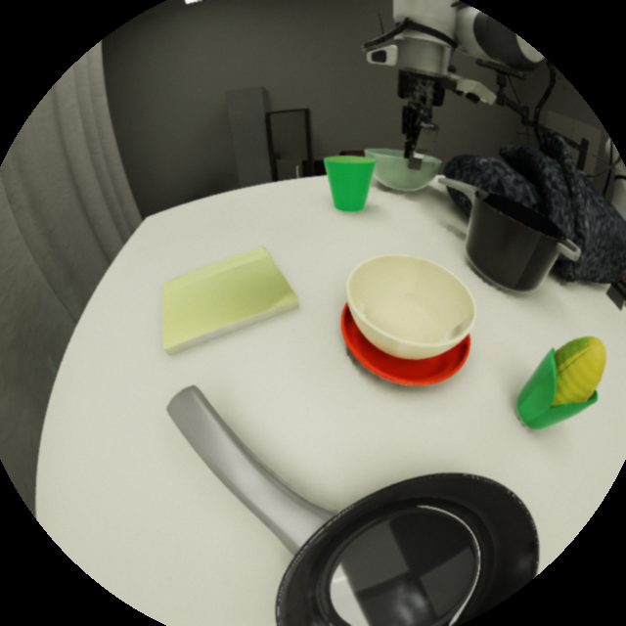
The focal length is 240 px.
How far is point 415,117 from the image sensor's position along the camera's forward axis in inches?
10.12

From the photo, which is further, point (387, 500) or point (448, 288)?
point (448, 288)

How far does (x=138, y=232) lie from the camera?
0.385 m

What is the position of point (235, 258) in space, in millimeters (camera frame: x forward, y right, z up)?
(239, -82, 58)

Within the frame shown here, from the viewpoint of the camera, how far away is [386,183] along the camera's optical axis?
0.421 metres

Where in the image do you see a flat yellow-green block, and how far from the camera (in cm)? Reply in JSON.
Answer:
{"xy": [190, 294], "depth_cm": 20.1}

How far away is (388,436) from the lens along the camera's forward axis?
117mm

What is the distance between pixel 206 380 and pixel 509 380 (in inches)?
8.59

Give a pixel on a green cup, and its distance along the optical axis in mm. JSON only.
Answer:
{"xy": [355, 170], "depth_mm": 279}

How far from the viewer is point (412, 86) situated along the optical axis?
208 millimetres

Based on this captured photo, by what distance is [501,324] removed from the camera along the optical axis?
0.167 metres

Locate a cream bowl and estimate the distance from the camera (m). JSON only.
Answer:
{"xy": [441, 316], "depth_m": 0.160}

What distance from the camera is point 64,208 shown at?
0.403m

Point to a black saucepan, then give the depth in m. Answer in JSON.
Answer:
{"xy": [506, 230], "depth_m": 0.158}

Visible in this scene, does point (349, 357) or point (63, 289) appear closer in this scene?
point (349, 357)

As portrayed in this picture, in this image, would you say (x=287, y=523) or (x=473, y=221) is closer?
(x=287, y=523)

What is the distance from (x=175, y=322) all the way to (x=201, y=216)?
29.4cm

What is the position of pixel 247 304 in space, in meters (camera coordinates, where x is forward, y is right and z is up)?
(0.186, -0.052, 0.007)

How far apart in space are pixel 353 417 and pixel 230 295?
0.138 m

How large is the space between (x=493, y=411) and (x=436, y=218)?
313 mm

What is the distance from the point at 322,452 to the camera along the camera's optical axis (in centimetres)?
11.3

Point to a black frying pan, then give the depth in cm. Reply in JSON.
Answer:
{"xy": [388, 558], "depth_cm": 6.6}
